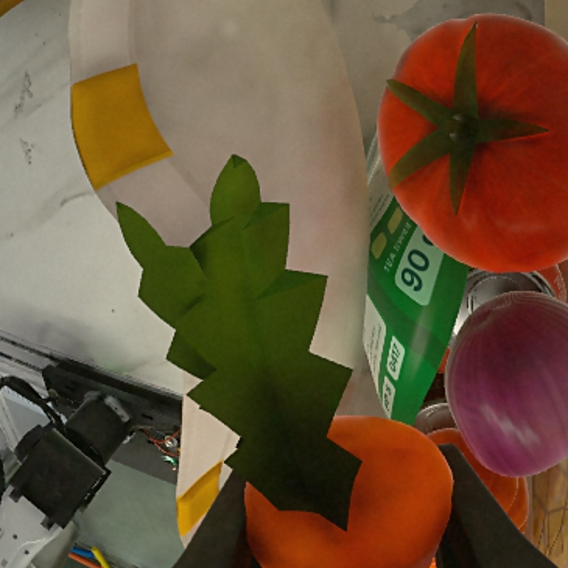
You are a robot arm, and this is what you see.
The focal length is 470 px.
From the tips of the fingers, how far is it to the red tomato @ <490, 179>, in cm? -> Right now, the red tomato @ <490, 179> is 7.9cm from the gripper tips.
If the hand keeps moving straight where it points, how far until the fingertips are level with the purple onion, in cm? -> Depth-wise, along the approach, the purple onion lies in front of the fingers by 3.2cm.
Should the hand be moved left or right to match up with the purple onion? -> With the gripper as reference, the purple onion sits to the right.
